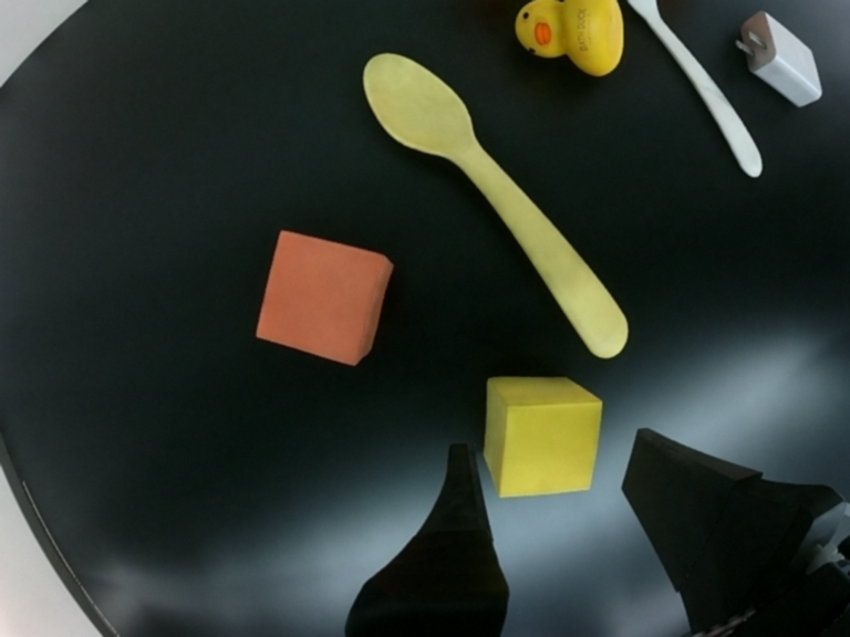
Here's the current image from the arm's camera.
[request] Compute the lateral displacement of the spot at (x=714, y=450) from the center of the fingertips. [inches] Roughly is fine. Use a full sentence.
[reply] The side offset from the fingertips to the spot at (x=714, y=450) works out to 5 inches to the right.
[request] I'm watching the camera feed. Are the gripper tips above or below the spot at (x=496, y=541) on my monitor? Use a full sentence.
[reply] The gripper tips appear above the spot at (x=496, y=541) in the picture.
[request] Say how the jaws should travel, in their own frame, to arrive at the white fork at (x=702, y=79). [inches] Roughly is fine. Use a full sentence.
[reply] You'd move 4 inches to the right, 6 inches up and 2 inches forward.
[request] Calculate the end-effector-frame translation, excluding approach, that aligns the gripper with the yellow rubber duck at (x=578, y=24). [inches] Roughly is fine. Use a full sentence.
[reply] In the wrist camera view, aligning the jaws with the yellow rubber duck at (x=578, y=24) takes a move of 1 inch to the right and 6 inches up.
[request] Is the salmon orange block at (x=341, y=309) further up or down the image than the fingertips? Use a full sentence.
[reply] The salmon orange block at (x=341, y=309) is further up in the image.
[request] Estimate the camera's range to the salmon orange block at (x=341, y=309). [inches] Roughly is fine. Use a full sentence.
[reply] Measured from the camera, the salmon orange block at (x=341, y=309) is 4 inches away.
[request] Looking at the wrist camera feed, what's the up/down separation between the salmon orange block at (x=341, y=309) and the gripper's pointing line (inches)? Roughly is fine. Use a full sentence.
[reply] Looking through the wrist camera, the vertical separation between the gripper's forward line and the salmon orange block at (x=341, y=309) is 2 inches up.
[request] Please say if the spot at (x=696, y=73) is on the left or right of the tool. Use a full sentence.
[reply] To center on the spot at (x=696, y=73), the arm must translate right.
